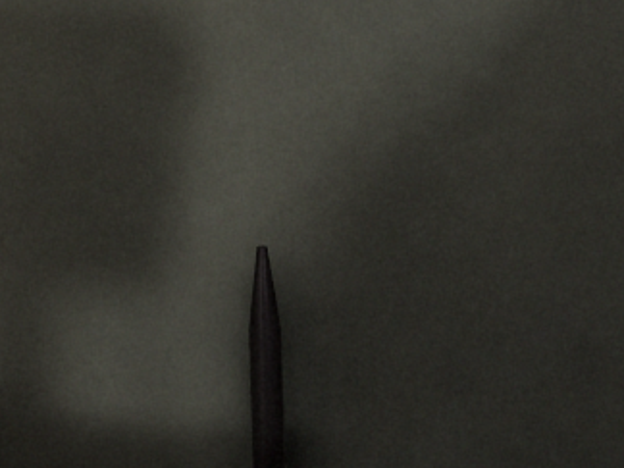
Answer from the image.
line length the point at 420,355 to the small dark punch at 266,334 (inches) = 0.9
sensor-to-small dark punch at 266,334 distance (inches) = 4.5
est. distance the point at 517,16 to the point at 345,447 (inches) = 2.8
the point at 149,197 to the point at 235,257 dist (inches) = 0.7
